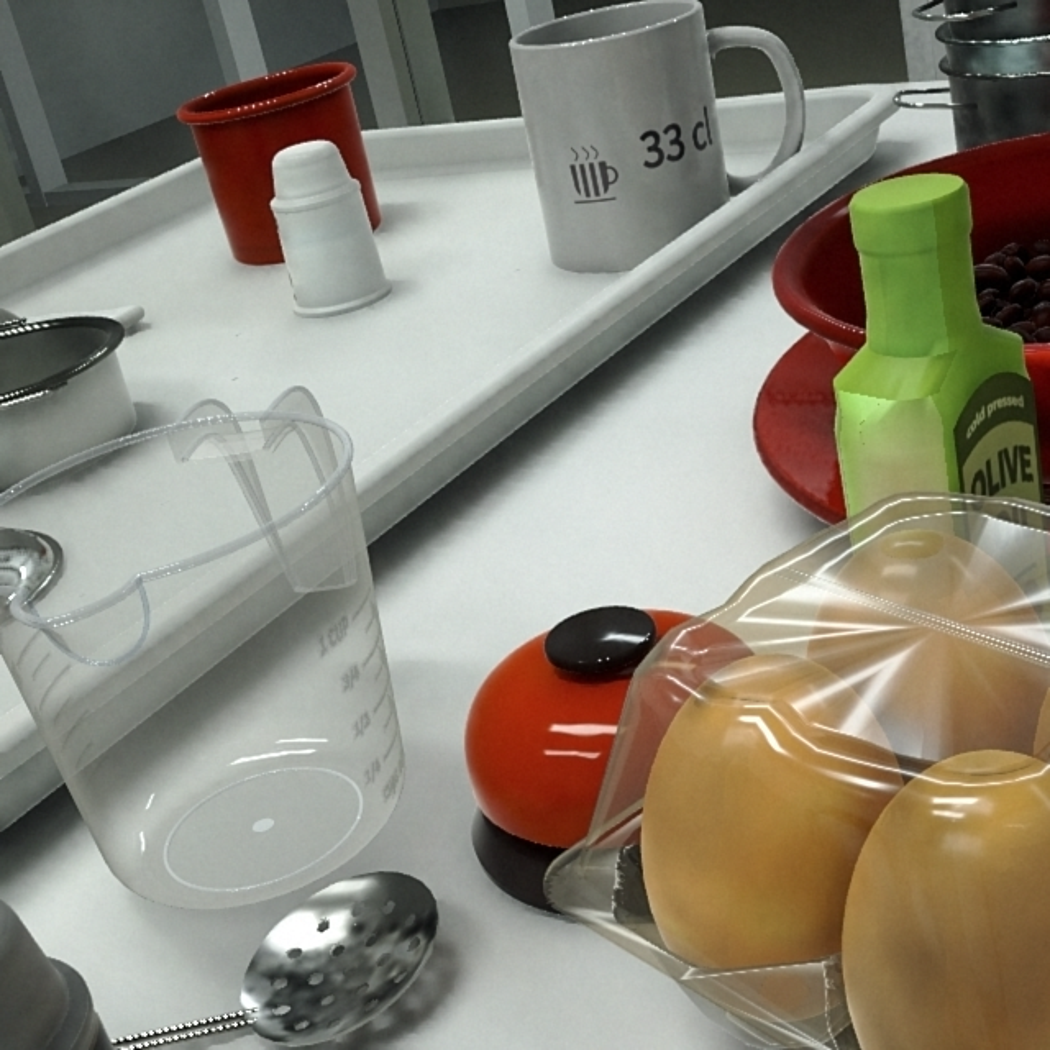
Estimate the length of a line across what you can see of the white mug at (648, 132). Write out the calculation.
Real size ≈ 12.2 cm
Edges: (529, 155), (805, 102)
Size in pixels = √((805 - 529)² + (155 - 102)²) = 281 px
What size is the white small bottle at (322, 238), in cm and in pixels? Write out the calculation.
Real size ≈ 7.4 cm
Edges: (293, 146), (347, 313)
Size in pixels = √((347 - 293)² + (313 - 146)²) = 176 px
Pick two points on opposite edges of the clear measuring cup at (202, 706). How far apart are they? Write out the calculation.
Real size ≈ 11.0 cm
Edges: (156, 428), (236, 906)
Size in pixels = √((236 - 156)² + (906 - 428)²) = 485 px
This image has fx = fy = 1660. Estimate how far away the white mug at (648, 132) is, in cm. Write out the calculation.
Depth = focal length · real size / size in pixels = 1660 · 12.2 / 281 = 72.1 cm
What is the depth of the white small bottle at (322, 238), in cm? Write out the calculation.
Depth = focal length · real size / size in pixels = 1660 · 7.4 / 176 = 69.8 cm
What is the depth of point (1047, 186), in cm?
50.6
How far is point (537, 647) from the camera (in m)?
0.345
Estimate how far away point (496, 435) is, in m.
0.547
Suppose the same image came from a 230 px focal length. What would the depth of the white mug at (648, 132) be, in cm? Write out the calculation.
Depth = focal length · real size / size in pixels = 230 · 12.2 / 281 = 10.0 cm
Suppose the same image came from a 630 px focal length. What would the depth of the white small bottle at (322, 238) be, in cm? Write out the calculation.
Depth = focal length · real size / size in pixels = 630 · 7.4 / 176 = 26.5 cm
